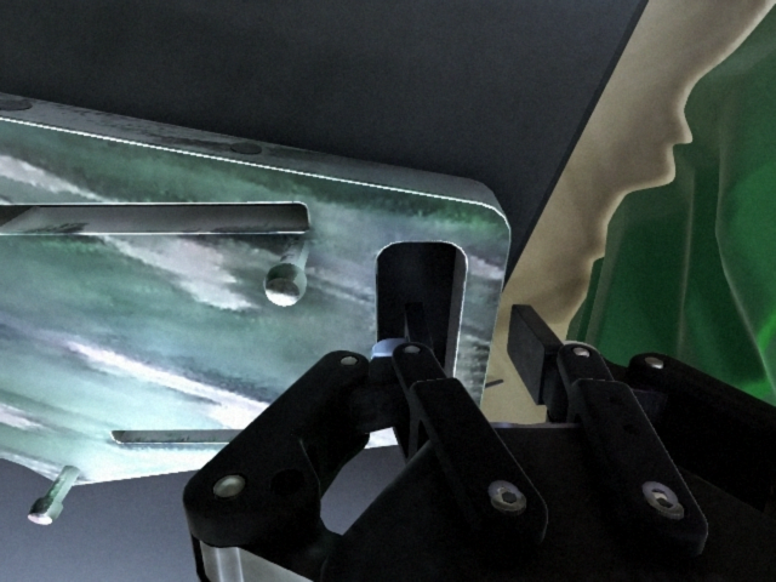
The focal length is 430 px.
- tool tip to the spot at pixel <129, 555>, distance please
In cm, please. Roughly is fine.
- Right now, the spot at pixel <129, 555> is 31 centimetres from the gripper tips.
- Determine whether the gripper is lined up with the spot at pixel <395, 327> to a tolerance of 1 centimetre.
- No
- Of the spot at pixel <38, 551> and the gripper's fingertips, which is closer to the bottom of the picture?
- The spot at pixel <38, 551> is nearer the bottom of the picture than the gripper's fingertips.
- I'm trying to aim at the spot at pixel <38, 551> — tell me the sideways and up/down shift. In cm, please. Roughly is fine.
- Getting the TCP in line with the spot at pixel <38, 551> takes 27 centimetres left and 20 centimetres down.
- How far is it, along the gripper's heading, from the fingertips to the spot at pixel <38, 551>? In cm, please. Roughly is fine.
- Along the gripper's pointing direction, the spot at pixel <38, 551> lies ahead of the fingertips by 6 centimetres.
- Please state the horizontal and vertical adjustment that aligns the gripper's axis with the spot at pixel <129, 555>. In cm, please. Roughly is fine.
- The alignment correction needed for the spot at pixel <129, 555> in gripper coordinates is 21 centimetres left and 21 centimetres down.
